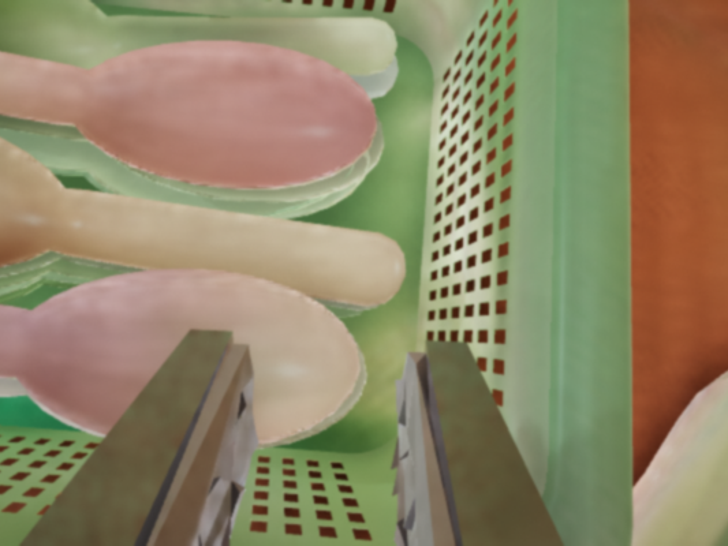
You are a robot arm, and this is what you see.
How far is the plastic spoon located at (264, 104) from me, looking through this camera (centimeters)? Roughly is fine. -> About 13 cm.
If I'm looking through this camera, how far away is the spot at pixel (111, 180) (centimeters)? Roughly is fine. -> About 14 cm.
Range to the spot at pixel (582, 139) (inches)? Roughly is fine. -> About 4 in.
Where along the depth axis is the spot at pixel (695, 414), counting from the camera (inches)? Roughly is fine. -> About 5 in.
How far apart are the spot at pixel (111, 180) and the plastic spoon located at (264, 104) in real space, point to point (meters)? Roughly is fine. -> About 0.04 m.
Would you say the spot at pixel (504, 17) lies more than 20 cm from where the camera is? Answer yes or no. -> No.
